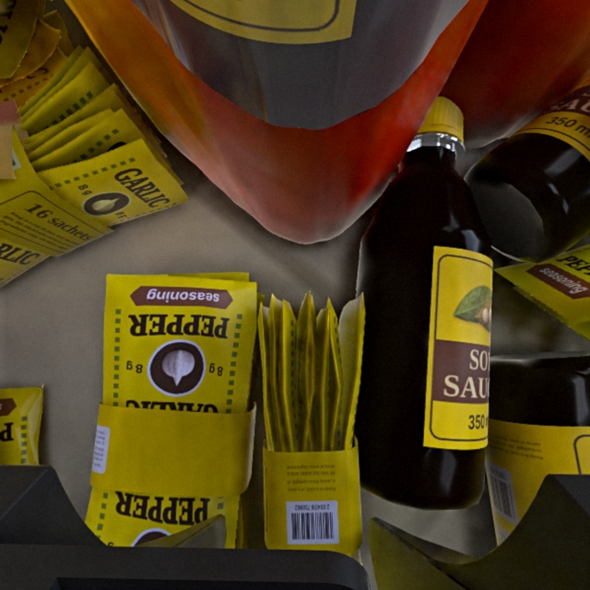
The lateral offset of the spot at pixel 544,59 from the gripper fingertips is 92 millimeters to the right.
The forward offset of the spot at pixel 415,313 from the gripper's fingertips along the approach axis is 25 millimeters.
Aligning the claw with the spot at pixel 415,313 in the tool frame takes 45 millimeters to the right and 79 millimeters up.
